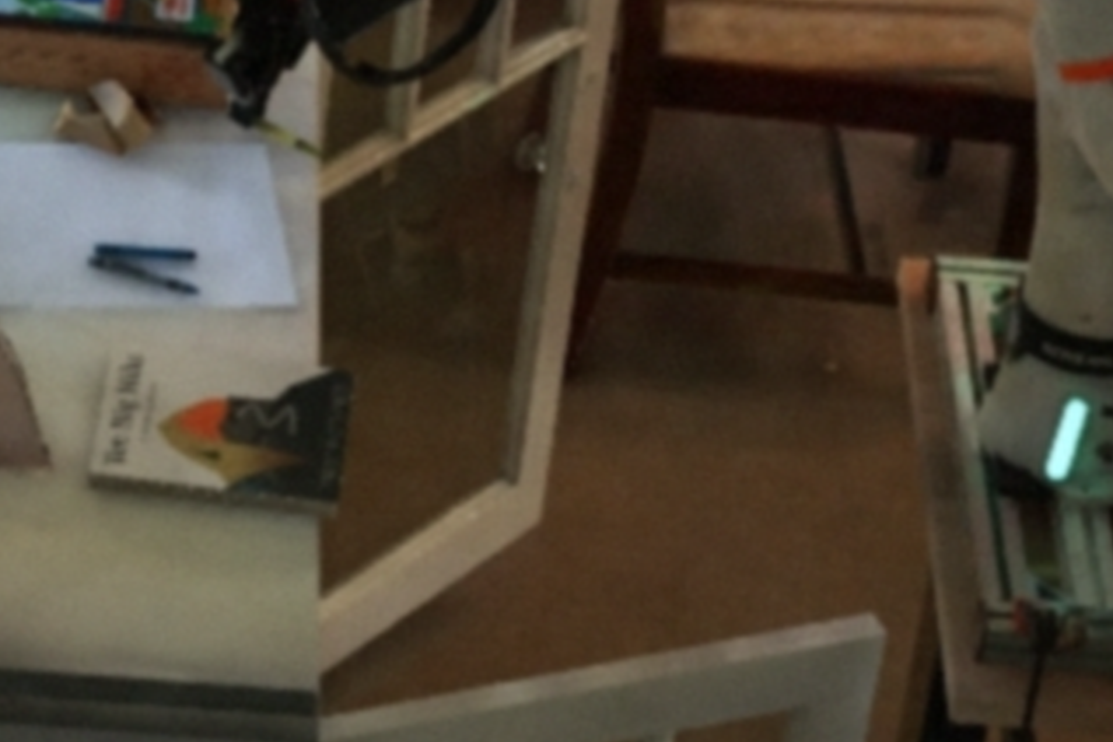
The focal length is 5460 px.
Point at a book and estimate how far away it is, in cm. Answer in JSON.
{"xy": [169, 432], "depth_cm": 398.0}
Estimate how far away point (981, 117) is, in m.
5.72
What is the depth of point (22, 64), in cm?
433.5
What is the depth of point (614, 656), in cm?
556.0
